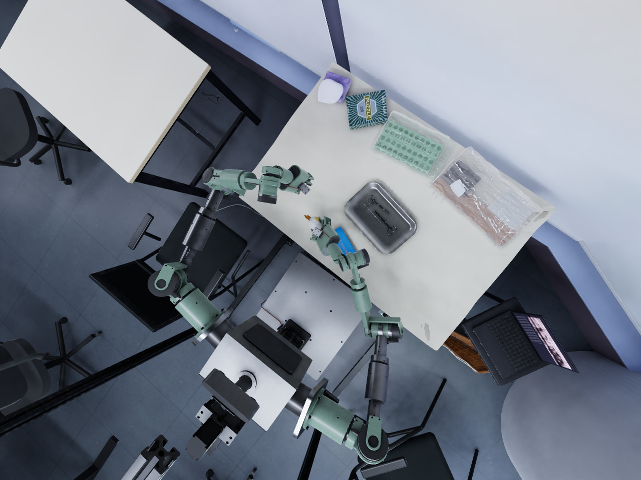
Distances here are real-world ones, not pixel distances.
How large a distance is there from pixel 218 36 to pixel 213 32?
51mm

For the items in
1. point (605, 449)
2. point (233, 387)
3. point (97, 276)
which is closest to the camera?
point (233, 387)

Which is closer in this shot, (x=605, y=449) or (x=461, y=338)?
(x=605, y=449)

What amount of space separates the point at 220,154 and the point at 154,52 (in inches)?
32.16

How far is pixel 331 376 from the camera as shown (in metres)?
2.193

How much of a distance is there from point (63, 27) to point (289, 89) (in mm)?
1300

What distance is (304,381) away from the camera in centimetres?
223.1

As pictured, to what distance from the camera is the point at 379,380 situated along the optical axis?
1.036m

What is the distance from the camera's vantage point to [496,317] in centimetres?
151.4

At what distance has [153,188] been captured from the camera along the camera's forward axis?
2.461 metres

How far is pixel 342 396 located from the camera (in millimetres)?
2179

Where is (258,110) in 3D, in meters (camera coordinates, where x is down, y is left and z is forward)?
(-0.970, 0.463, 2.290)

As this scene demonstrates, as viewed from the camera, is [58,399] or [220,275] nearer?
[58,399]

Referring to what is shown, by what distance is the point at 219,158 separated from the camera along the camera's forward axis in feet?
7.715

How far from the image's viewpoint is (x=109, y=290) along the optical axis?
4.977ft

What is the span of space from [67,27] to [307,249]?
6.077 feet

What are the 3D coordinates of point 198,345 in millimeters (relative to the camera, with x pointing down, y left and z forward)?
(825, 954, 2391)
